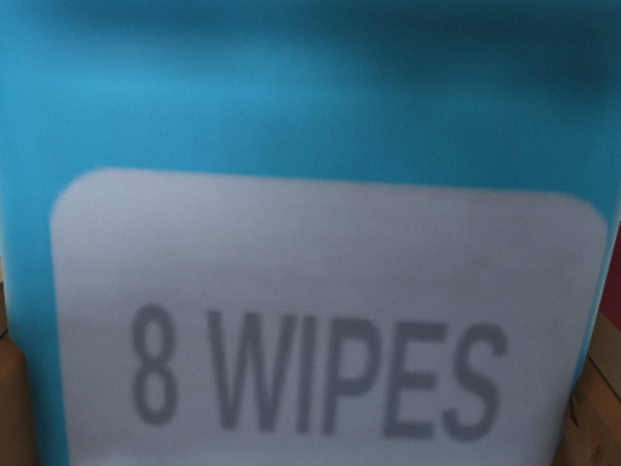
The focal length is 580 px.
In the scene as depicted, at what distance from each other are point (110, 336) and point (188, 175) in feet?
0.052

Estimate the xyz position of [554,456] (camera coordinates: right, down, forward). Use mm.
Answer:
(22, 21, 54)

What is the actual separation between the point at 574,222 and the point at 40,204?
0.041 metres

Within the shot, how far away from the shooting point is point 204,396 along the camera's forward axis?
5.0 centimetres

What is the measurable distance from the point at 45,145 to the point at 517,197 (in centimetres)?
3.5

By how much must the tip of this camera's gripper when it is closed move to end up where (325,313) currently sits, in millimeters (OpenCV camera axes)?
(2, -5, -20)

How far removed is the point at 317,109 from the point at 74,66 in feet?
0.057

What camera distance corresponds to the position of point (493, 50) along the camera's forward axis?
40mm

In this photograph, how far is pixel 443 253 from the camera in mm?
45

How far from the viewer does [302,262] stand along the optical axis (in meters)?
0.046

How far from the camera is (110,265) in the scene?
0.047 metres

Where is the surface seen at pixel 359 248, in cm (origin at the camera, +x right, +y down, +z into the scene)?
(0.4, 0.1, 4.5)

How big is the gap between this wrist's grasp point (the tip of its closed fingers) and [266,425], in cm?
1.7

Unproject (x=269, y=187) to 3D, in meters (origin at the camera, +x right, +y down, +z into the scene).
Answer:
(-0.003, -0.003, 0.044)

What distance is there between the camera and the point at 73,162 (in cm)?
4.4

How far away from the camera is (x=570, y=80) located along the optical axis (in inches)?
1.60

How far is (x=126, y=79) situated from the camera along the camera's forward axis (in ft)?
0.137

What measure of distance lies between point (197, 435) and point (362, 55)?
0.035 metres

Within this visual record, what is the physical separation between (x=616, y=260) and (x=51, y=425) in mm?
91

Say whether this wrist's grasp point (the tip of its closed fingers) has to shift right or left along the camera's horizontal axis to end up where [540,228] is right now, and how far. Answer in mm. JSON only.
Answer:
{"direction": "right", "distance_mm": 19}

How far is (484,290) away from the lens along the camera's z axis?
0.152ft
